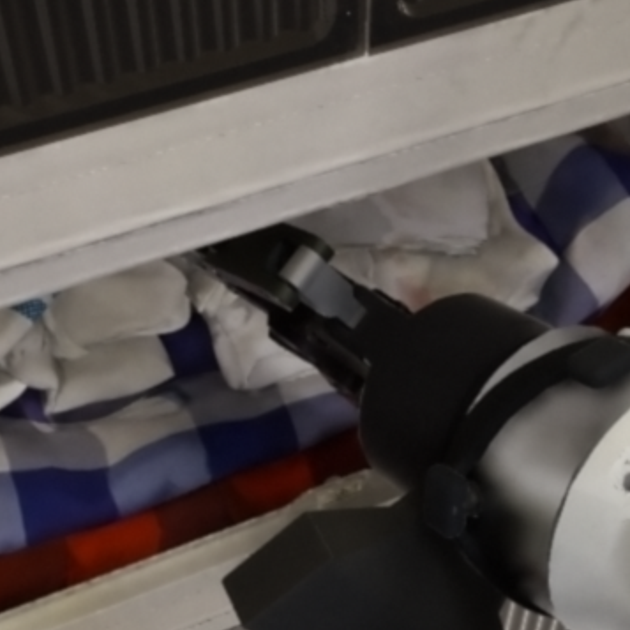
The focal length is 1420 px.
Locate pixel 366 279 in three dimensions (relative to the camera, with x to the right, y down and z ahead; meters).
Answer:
(0.025, -0.017, 0.694)

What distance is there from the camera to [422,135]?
17.77 inches

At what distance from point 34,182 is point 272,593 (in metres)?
0.135

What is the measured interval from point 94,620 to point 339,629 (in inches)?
7.75

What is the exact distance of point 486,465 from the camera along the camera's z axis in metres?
0.420

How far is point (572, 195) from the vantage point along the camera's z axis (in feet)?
2.339

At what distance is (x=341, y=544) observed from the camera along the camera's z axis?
1.369 feet

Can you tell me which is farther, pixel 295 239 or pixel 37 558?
pixel 37 558

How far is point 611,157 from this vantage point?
27.69 inches

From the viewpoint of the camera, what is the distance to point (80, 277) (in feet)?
1.432

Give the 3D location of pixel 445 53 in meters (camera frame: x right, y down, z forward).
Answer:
(0.039, -0.078, 0.428)

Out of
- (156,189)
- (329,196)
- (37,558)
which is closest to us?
(156,189)

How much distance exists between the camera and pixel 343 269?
0.704 m

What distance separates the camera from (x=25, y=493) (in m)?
0.610

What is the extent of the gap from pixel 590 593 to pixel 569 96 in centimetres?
16.7

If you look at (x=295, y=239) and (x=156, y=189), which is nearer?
(x=156, y=189)

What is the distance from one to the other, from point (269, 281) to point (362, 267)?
0.238 m

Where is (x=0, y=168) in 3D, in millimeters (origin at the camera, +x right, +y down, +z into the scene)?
(-84, -39, 391)

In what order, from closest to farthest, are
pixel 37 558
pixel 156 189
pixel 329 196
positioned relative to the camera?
1. pixel 156 189
2. pixel 329 196
3. pixel 37 558

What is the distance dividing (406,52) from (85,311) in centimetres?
30.6

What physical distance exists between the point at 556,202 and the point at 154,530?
0.261 m

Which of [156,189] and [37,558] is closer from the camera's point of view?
[156,189]

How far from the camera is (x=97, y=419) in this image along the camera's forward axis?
26.22 inches
